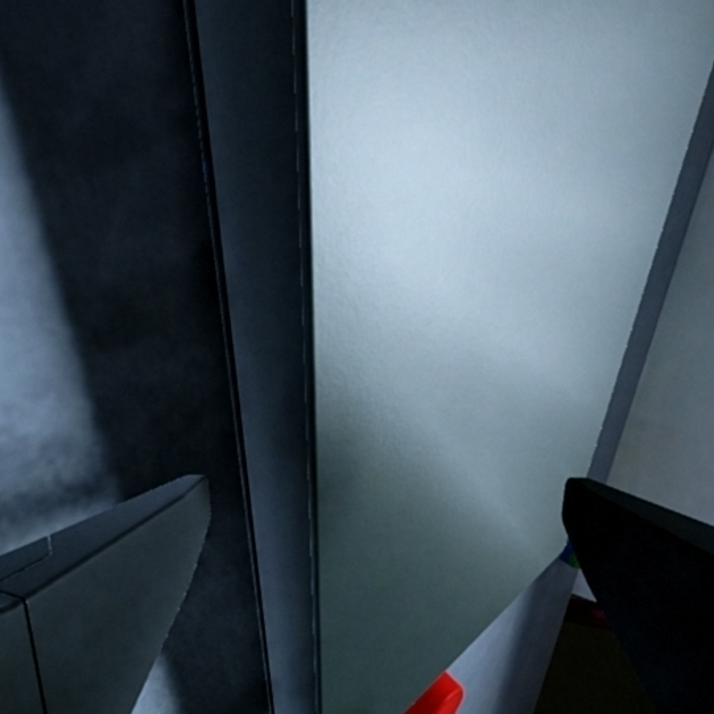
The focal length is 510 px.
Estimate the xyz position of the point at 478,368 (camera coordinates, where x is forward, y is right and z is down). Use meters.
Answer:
(0.131, 0.031, 0.003)

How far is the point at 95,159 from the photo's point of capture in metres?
0.088

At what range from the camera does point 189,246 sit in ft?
0.342

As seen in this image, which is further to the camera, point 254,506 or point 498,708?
point 498,708

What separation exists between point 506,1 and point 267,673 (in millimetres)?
195

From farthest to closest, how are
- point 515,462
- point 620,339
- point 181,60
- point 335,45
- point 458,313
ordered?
point 620,339
point 515,462
point 458,313
point 181,60
point 335,45

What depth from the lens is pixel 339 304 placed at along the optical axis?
9.0cm

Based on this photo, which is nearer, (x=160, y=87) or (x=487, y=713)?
(x=160, y=87)

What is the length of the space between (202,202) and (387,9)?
49 millimetres

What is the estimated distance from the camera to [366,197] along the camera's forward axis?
3.35 inches

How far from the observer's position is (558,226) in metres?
0.132

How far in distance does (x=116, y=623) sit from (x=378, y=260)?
0.070m

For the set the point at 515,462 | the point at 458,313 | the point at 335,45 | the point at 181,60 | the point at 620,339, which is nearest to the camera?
the point at 335,45

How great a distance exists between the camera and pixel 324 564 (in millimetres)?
116

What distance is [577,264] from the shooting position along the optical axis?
0.147 meters

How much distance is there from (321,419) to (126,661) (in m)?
0.048

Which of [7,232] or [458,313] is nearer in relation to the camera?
[7,232]

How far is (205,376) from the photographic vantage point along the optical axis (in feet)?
0.386

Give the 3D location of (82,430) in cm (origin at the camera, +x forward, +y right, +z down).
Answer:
(10.3, -5.4, 1.5)

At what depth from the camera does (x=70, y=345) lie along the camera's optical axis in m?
0.096

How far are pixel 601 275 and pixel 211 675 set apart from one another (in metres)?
0.175

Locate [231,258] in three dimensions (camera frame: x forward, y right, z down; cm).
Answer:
(10.1, -2.4, -1.9)
